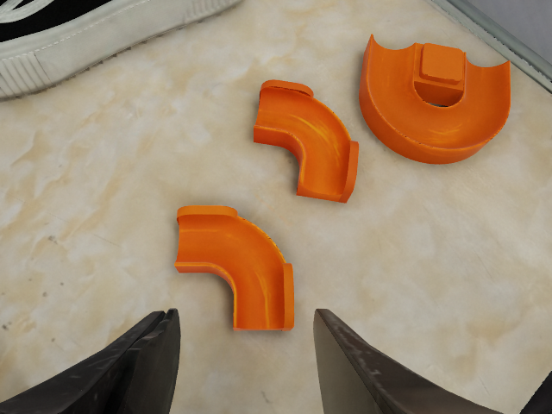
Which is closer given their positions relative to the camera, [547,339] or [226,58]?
[547,339]

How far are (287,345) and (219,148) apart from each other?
0.127m

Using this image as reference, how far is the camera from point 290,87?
265 mm

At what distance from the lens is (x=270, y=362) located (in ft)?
0.768

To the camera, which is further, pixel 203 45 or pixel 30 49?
pixel 203 45

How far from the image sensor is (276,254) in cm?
23.8

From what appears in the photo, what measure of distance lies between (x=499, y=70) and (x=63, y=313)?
12.31 inches

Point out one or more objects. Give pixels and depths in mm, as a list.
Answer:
- orange marble run bend (244,248): 246 mm
- orange curved toy (416,81): 281 mm

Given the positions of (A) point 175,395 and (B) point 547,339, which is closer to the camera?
(A) point 175,395

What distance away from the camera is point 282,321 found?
0.751 ft

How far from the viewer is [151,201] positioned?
262mm

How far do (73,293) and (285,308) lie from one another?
119mm

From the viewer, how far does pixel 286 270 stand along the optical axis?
226 mm

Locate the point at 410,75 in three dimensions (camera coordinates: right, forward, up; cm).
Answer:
(8.8, 28.4, 8.6)

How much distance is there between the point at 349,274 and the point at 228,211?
0.263ft

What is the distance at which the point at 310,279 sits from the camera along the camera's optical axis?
25.1cm

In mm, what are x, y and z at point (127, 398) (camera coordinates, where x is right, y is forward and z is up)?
(-33, 95, -42)

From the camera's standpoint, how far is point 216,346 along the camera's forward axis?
23.6cm
